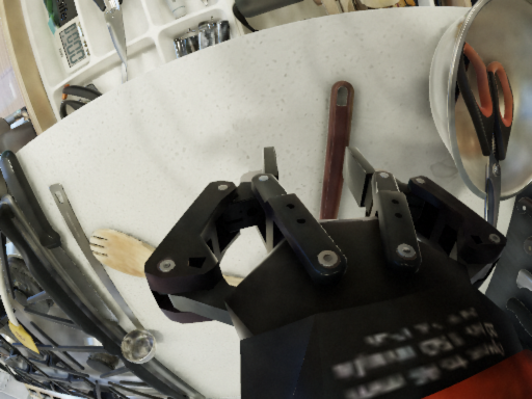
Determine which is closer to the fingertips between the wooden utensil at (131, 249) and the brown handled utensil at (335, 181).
the brown handled utensil
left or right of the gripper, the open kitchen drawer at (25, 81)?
Going by the photo, left.
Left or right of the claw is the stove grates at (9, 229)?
Left, judging by the image.
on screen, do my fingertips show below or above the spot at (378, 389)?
In the frame, the fingertips are above the spot at (378, 389).
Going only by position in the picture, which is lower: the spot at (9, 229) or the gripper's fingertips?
In the picture, the spot at (9, 229) appears lower than the gripper's fingertips.
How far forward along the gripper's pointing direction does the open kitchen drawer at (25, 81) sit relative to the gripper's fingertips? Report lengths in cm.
Around 14.3cm forward.
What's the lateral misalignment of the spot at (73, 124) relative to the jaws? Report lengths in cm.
21.2cm to the left, roughly.
